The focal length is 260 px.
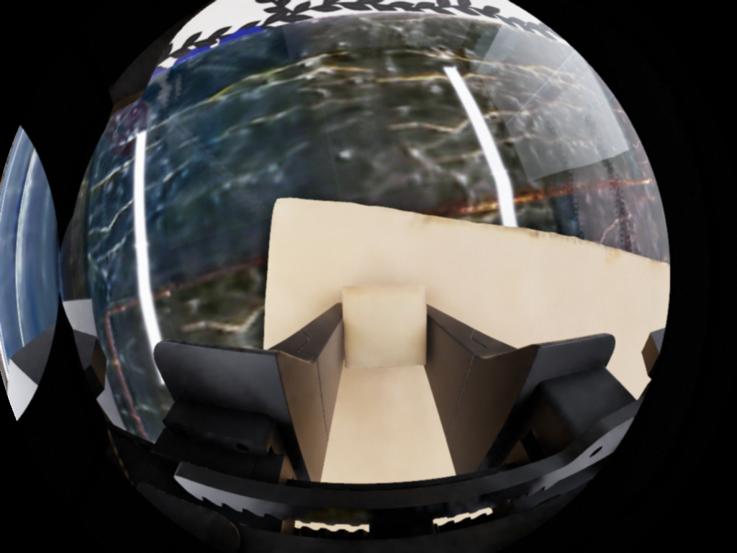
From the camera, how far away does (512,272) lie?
0.440 ft

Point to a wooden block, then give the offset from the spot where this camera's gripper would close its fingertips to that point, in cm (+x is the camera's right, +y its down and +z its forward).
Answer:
(391, 312), offset (0.4, -0.4, -2.3)

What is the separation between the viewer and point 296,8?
0.144 metres

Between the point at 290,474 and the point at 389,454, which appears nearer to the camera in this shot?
the point at 290,474

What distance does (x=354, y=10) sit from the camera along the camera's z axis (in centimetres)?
14.7

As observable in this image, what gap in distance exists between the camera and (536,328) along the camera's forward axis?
13.5 centimetres

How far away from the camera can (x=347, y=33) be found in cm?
14.2

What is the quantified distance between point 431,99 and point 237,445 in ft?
0.633

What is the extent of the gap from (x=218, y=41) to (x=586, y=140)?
0.338 m

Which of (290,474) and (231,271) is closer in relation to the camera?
(290,474)

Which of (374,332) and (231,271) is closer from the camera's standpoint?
(374,332)

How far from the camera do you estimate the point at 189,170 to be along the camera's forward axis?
0.132 metres

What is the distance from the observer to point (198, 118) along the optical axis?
133 millimetres

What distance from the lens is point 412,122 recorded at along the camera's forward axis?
141 millimetres

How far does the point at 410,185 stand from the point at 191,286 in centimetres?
14.0

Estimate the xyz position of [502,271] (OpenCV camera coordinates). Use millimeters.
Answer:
(75, -3, 133)

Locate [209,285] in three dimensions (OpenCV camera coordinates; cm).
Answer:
(-9.1, 0.5, 13.1)

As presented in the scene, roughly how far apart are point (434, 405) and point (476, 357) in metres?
0.084
